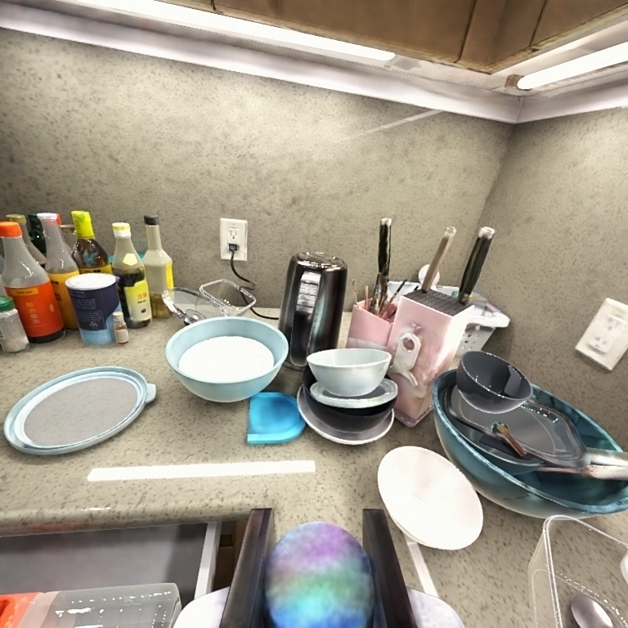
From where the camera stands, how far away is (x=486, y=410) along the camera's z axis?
445 mm

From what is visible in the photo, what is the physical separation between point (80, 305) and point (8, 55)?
51.7 centimetres

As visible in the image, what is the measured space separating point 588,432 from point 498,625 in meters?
0.31

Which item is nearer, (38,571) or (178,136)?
(38,571)

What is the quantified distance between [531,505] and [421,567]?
15.3cm

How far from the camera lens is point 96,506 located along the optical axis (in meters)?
0.36

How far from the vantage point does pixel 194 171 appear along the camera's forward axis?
0.71 metres

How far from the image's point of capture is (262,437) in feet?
1.53

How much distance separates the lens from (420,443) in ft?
1.67

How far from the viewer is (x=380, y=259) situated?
620 mm

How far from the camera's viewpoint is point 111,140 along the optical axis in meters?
0.66

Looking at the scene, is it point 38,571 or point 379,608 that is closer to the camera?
point 379,608

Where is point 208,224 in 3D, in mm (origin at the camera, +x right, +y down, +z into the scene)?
(-286, -242, 772)

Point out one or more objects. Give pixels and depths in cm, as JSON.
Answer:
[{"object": "round lid", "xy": [66, 405], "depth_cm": 48.5}, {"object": "small dark grey container", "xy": [482, 374], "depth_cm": 51.3}, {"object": "dark sauce bottle", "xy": [86, 257], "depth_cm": 64.3}]

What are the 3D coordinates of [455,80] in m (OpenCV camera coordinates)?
(0.338, -0.560, 0.687)

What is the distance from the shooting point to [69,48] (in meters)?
0.58

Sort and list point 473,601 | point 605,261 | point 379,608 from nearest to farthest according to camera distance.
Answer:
point 379,608, point 473,601, point 605,261

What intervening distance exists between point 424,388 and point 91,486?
520 millimetres
